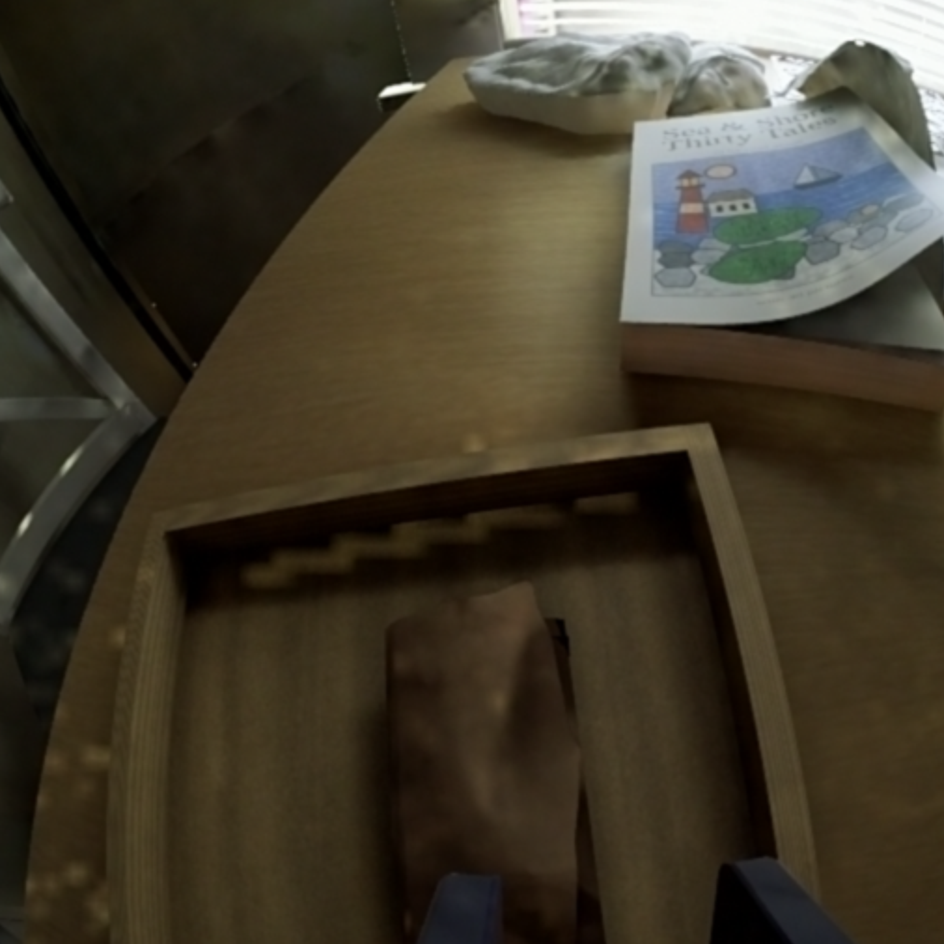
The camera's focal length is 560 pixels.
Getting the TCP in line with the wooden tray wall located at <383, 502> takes 5.1 cm left and 6.8 cm up.
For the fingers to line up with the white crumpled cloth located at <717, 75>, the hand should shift 10.9 cm right.
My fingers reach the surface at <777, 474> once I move 6.4 cm right, 8.0 cm up and 9.8 cm forward.
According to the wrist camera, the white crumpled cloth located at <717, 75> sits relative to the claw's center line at 38.0 cm up.
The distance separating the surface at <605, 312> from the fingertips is 20.1 cm.
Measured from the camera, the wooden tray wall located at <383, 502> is 14.5 cm away.
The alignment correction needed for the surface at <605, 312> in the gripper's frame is 1.6 cm right and 15.2 cm up.
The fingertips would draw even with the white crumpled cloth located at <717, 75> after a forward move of 17.4 cm.
